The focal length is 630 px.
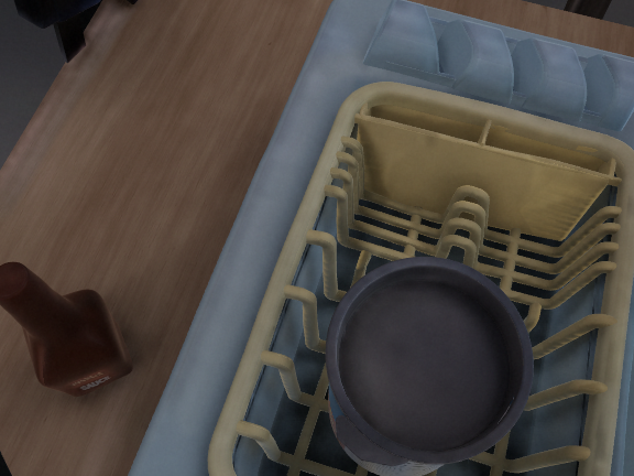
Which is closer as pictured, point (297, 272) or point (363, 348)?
point (363, 348)

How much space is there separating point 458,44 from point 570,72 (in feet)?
0.163

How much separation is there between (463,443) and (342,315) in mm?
54

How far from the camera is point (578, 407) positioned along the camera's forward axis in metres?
0.234

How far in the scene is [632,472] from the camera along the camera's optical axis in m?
0.269

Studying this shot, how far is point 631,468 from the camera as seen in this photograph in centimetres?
27.0

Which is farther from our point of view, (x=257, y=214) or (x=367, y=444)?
(x=257, y=214)

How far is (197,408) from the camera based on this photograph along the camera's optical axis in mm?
225

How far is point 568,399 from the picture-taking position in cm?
24.5

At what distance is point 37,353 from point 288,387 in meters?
0.104

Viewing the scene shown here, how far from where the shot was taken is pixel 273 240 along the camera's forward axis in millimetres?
254

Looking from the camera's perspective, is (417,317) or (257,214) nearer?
(417,317)

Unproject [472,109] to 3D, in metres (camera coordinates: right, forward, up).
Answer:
(0.067, 0.271, 0.055)

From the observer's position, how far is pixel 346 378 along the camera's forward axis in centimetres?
20.4

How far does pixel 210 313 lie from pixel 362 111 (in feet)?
0.353

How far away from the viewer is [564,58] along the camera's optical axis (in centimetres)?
26.9

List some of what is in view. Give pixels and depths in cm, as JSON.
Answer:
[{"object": "yellow dish rack", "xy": [479, 172], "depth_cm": 27.5}, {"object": "brown sauce bottle", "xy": [70, 358], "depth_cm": 26.5}]

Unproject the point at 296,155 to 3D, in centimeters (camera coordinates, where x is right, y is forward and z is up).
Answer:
(-0.9, 27.1, 3.5)
